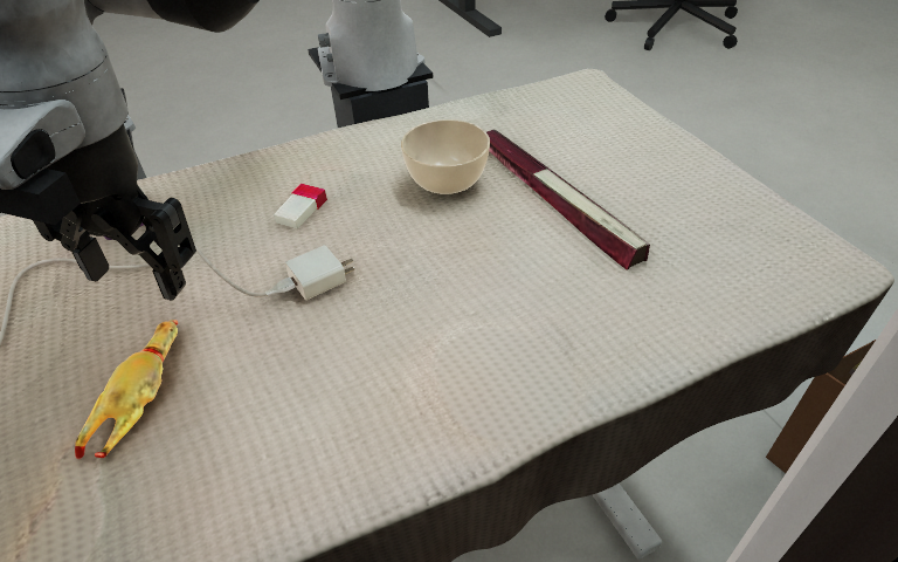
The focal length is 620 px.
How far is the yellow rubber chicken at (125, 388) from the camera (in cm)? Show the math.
Physical span ≈ 4.0 cm
Edge pixels: (109, 379), (148, 402)
Span in pixels = sqrt((148 - 109)^2 + (402 - 379)^2) = 45 px
Distance from the camera = focal length * physical span / span in pixels = 620 * 4.0 / 45 = 55.1 cm
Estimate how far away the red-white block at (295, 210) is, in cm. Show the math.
Physical span ≈ 4.9 cm
Edge pixels: (282, 224), (307, 198)
Span in pixels = sqrt((307 - 282)^2 + (224 - 198)^2) = 36 px
Distance from the camera = focal length * physical span / span in pixels = 620 * 4.9 / 36 = 84.4 cm
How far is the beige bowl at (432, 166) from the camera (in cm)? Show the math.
Physical span ≈ 10.7 cm
Edge pixels: (403, 156), (487, 156)
Span in pixels = 487 - 403 = 84 px
Distance from the camera = focal length * physical span / span in pixels = 620 * 10.7 / 84 = 79.0 cm
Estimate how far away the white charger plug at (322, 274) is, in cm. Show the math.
Physical span ≈ 5.0 cm
Edge pixels: (313, 250), (329, 289)
Span in pixels = sqrt((329 - 313)^2 + (289 - 250)^2) = 42 px
Distance from the camera = focal length * physical span / span in pixels = 620 * 5.0 / 42 = 73.8 cm
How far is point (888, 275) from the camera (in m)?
0.697
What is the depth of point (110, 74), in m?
0.433
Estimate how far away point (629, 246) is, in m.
0.708
